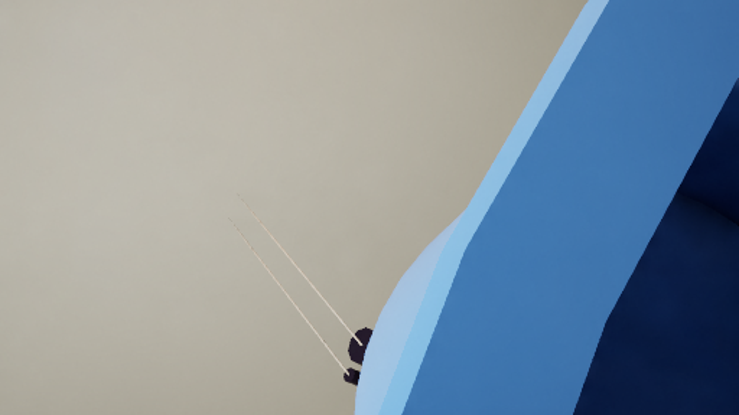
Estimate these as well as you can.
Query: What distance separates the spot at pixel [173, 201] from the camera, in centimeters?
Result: Measured from the camera, the spot at pixel [173, 201] is 136 centimeters away.
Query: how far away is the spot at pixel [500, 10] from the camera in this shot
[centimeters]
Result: The photo places the spot at pixel [500, 10] at a depth of 152 centimeters.
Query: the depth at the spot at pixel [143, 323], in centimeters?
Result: The spot at pixel [143, 323] has a depth from the camera of 144 centimeters.
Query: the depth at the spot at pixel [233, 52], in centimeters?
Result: The camera sees the spot at pixel [233, 52] at a depth of 129 centimeters.
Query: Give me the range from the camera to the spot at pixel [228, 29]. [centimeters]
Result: Measured from the camera, the spot at pixel [228, 29] is 127 centimeters away.
